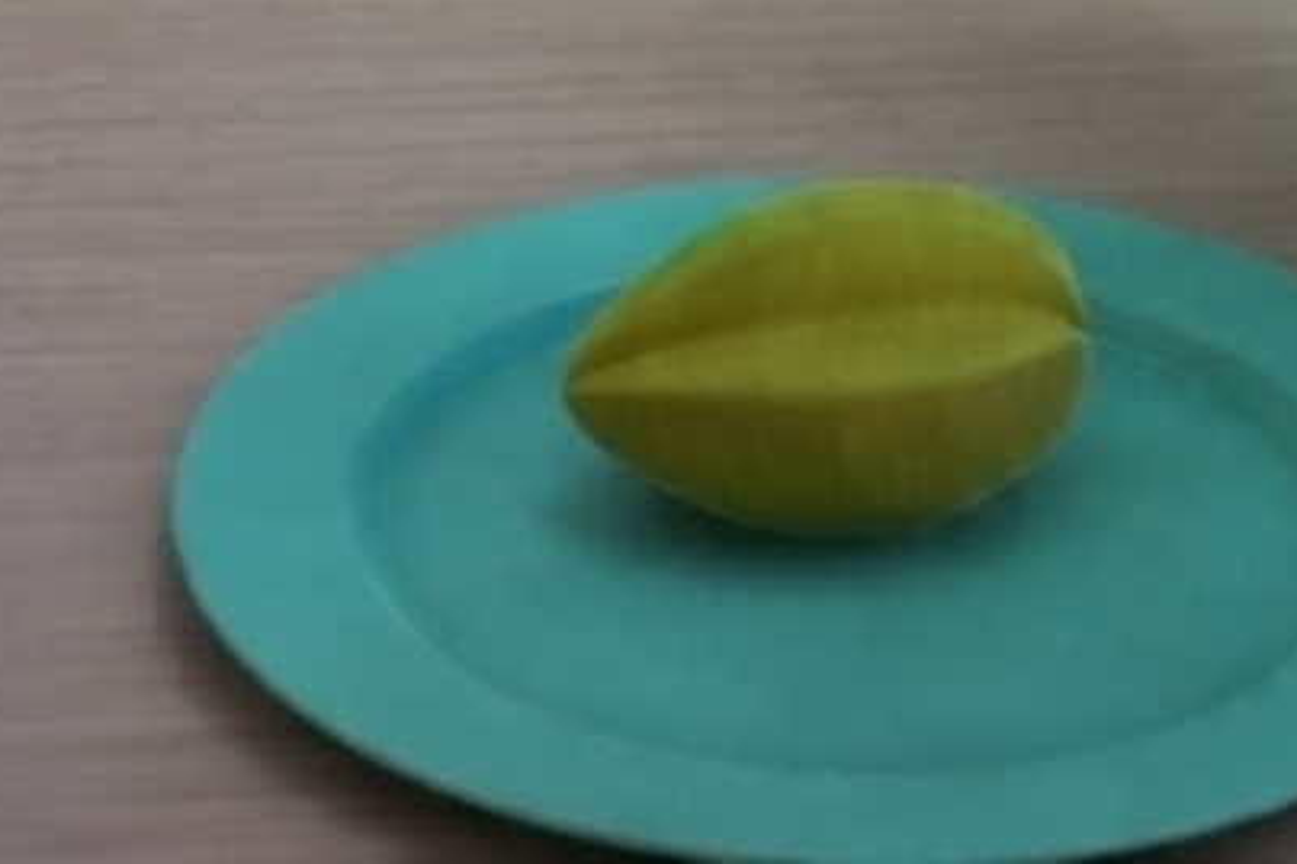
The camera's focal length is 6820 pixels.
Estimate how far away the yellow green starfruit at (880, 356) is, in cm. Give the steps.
Physical span ~ 9.4 cm
Edges: (572, 356), (1091, 356)
Apparent span = 1091 - 572 = 519 px
Distance = focal length * physical span / apparent span = 6820 * 9.4 / 519 = 123.5 cm
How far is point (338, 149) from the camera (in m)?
1.385
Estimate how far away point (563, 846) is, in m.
1.156
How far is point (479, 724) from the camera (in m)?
1.164
